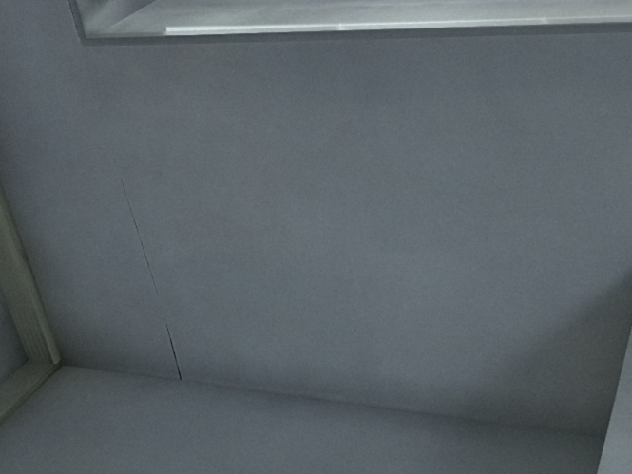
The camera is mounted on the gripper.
Where along the depth axis is point [357, 390], counting from the camera? Use centimeters. 111.7cm
I'd like to know the distance between point [467, 241] and point [311, 99]. Use centimeters. 20.7cm
what is distance of point [235, 83] to the camera
Use centimeters. 98.7cm
how far is it point [357, 390] to point [235, 83]
Use centimeters. 37.6cm
In three-dimensional space, how far apart are point [344, 473] and point [504, 348]? Use centimeters. 21.1cm
Give me the depth of point [366, 363]. Use centimeters. 109.2cm
